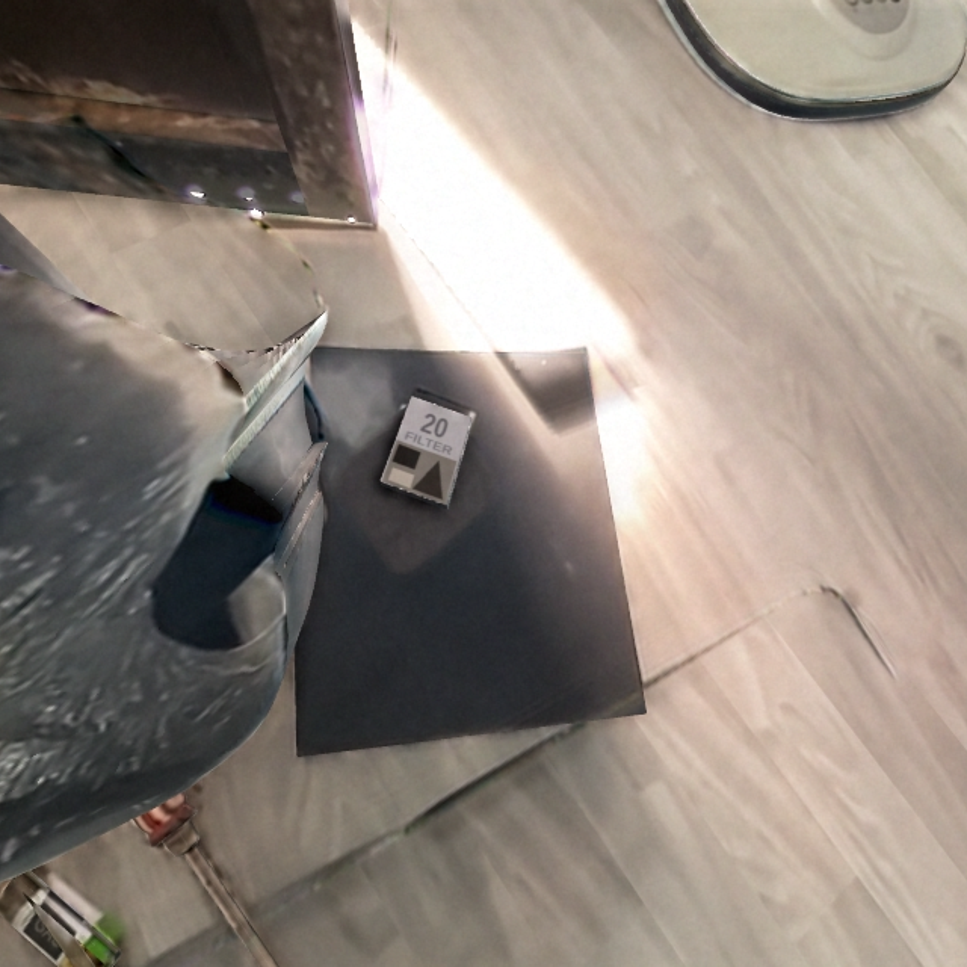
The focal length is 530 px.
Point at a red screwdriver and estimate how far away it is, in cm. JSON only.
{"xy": [179, 825], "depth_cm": 30.4}
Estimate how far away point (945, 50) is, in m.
0.564
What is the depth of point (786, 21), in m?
0.527
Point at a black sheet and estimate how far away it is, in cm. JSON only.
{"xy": [532, 653], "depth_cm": 37.3}
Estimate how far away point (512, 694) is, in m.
0.364
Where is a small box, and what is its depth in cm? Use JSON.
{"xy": [417, 475], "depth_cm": 38.1}
